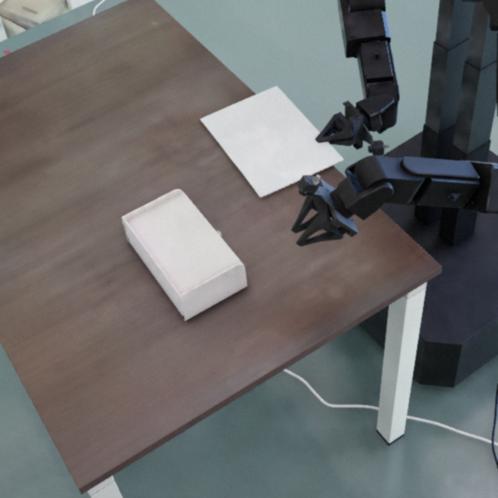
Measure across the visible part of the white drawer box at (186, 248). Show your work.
True size ≈ 15.3 cm
Opposite edges: (152, 274), (214, 229)
Size in the image = √((214 - 152)² + (274 - 229)²) = 77 px
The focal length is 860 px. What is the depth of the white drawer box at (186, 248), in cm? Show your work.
Distance from the camera = focal length × true size / size in the image = 860 × 15.3 / 77 = 170.9 cm
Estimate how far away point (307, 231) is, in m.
1.512
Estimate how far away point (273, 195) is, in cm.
185.1
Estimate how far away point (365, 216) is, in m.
1.489
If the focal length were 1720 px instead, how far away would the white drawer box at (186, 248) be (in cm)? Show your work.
Distance from the camera = focal length × true size / size in the image = 1720 × 15.3 / 77 = 341.8 cm
